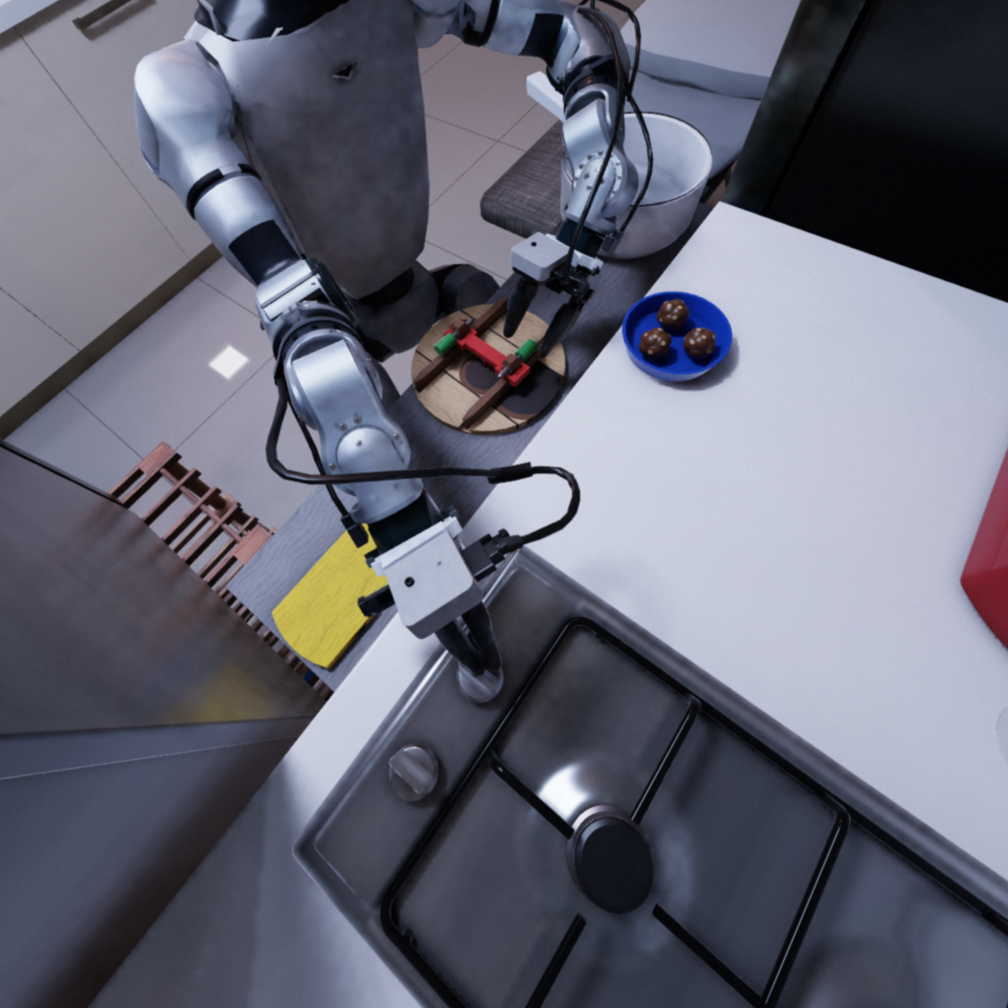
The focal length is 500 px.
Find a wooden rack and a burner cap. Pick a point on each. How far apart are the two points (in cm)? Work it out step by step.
Wooden rack: at (158, 463), depth ≈ 73.8 cm
Burner cap: at (606, 851), depth ≈ 32.1 cm
Gap across the image ≈ 59.7 cm
Depth gap = 73.8 - 32.1 = 41.7 cm
Distance = √(gap across the image² + depth gap²) = √(59.7² + 41.7²) = 72.8 cm
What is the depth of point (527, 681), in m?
0.39
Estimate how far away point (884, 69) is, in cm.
52.8
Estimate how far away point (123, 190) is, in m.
1.50
